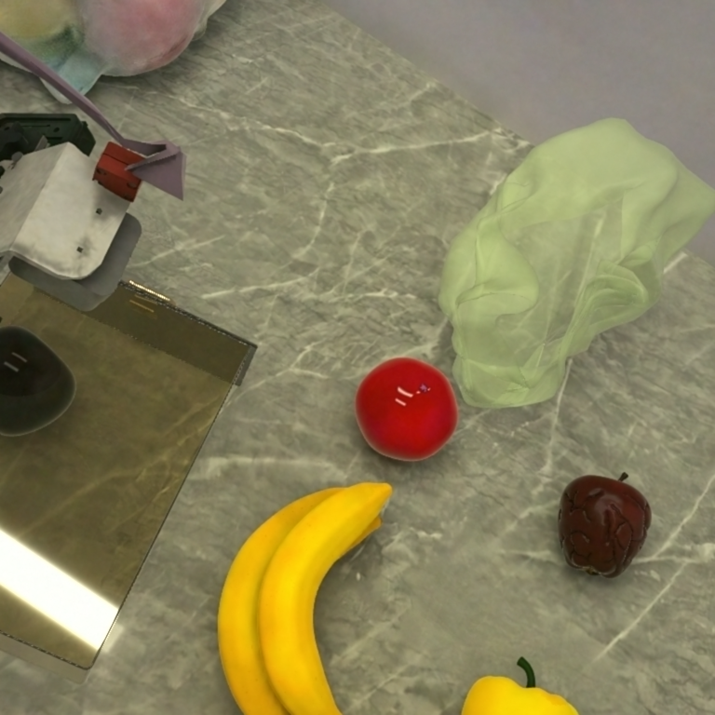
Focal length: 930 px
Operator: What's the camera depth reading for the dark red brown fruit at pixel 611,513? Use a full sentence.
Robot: From the viewpoint of this photo, the dark red brown fruit at pixel 611,513 is 25.2 inches away.
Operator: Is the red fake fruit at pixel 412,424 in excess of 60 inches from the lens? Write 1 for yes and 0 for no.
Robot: 0
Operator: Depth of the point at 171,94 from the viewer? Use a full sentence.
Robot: The range from the camera to the point at 171,94 is 30.2 inches.
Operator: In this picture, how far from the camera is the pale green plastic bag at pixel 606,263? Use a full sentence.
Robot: The pale green plastic bag at pixel 606,263 lies at roughly 23.7 inches from the camera.
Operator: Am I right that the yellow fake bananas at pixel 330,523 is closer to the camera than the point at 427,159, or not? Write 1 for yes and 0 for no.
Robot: 1
